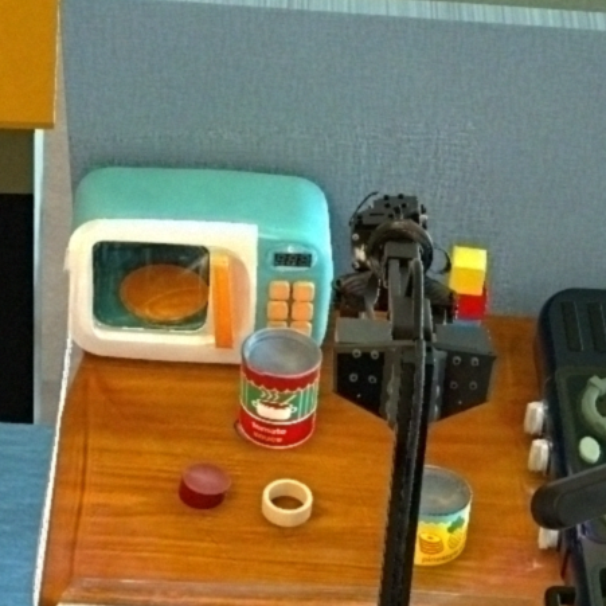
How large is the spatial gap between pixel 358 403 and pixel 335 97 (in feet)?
1.819

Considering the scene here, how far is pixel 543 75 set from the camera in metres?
2.009

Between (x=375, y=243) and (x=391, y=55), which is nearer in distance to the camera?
(x=375, y=243)

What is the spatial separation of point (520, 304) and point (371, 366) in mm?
671

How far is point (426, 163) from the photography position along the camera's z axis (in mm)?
2068

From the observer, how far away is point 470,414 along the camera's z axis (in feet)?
6.752

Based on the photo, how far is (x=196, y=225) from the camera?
6.523 ft

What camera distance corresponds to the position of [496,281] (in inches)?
84.69

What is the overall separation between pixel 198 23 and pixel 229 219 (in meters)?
0.168

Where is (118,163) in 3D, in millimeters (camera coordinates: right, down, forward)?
(-163, -124, 2071)

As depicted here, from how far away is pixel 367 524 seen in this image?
194.0 centimetres

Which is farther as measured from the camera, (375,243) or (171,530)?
(171,530)

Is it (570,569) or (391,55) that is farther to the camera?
(391,55)

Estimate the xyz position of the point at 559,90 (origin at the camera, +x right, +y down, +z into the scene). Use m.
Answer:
(0.221, -0.183, 2.019)

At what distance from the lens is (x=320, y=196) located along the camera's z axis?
205.9cm

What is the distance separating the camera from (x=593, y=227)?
2111 millimetres

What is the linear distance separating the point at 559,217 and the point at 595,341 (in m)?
0.118

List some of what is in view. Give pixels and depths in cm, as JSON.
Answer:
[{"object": "tomato sauce can", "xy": [274, 379], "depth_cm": 195.7}, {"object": "round block", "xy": [195, 487], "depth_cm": 193.3}, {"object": "stove knob", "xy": [534, 422], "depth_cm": 202.3}, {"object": "yellow cube", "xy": [473, 272], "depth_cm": 203.0}, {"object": "ring", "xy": [276, 491], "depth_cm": 195.1}, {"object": "teal toy microwave", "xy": [168, 258], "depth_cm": 201.5}]
